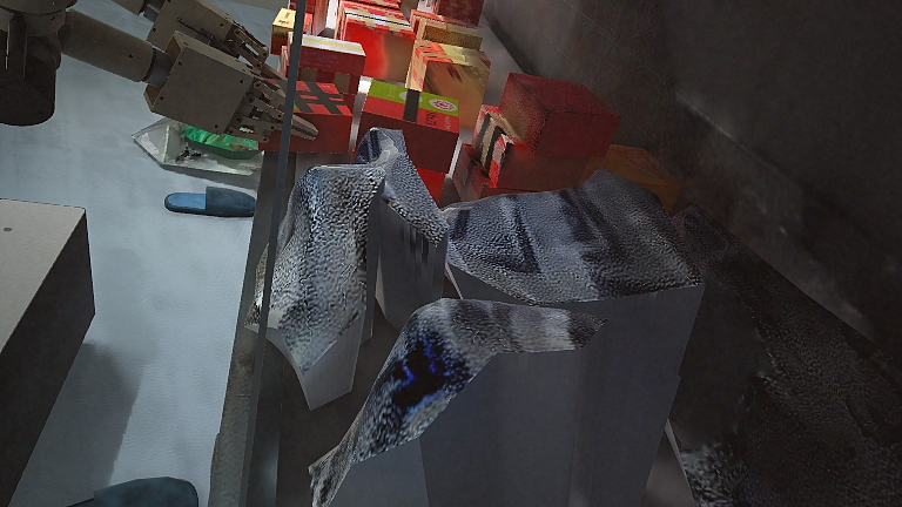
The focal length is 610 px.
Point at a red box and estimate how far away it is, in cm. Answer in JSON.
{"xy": [560, 113], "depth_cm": 69.5}
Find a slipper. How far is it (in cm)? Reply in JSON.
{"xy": [230, 201], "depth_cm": 167.4}
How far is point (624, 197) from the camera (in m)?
0.58
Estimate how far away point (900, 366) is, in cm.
38.6
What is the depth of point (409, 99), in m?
0.78
